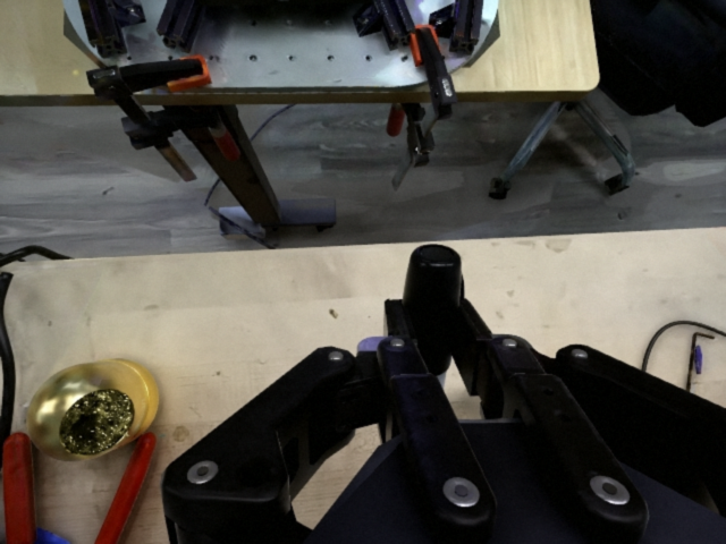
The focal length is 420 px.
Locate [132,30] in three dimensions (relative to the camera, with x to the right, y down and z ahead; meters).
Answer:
(-0.235, -0.247, 0.425)

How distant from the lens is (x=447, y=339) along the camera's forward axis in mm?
158

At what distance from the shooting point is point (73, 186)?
122.4cm

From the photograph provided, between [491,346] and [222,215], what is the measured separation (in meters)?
1.091

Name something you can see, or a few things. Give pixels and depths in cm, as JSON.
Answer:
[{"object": "red handled pliers", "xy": [20, 512], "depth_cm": 30.4}]

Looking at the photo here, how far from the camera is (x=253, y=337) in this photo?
346 millimetres

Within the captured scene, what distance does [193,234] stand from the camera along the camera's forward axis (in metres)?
1.224

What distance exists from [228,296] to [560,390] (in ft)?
0.982

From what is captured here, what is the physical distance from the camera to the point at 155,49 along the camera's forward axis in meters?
0.424

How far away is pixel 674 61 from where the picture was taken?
0.764 m

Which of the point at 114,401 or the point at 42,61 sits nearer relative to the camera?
the point at 114,401

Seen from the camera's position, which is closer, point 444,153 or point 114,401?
point 114,401

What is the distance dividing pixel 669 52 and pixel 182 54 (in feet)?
2.760

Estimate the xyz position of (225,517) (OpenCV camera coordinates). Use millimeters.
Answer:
(-24, 43, 73)

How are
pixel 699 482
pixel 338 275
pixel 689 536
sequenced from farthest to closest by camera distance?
pixel 338 275, pixel 699 482, pixel 689 536

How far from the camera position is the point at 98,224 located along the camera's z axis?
1.212 m

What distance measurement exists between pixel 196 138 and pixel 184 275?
372 mm

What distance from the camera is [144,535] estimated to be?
32.0 centimetres
